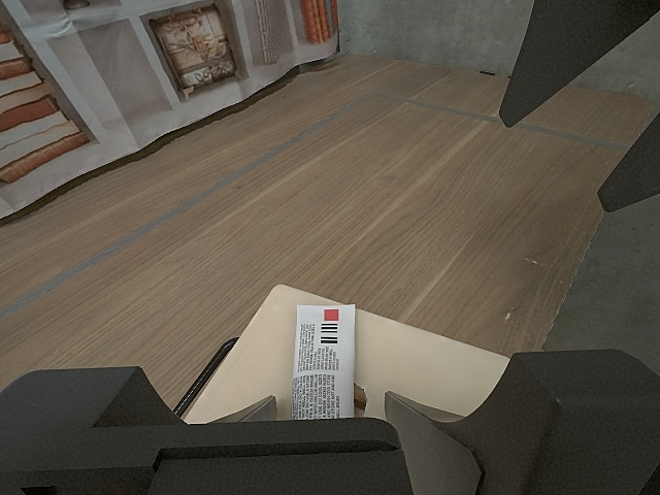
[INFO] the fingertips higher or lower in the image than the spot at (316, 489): Higher.
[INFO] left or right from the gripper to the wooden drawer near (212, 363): Left.
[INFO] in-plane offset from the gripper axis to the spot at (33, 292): Left 0.35 m; down 0.08 m.
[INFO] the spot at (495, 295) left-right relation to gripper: Right.
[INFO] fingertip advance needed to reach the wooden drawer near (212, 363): 0.08 m.
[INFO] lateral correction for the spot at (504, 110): Right.
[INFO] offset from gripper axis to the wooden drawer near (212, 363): Left 0.09 m; down 0.06 m.
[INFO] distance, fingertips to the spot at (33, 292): 0.42 m.
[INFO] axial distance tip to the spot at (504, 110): 0.07 m.
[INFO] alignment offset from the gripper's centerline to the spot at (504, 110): Right 0.09 m; up 0.13 m.
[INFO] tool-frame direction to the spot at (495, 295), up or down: Down.
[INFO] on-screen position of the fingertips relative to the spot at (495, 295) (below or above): Below.
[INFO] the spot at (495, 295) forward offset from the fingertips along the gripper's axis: 0.16 m.
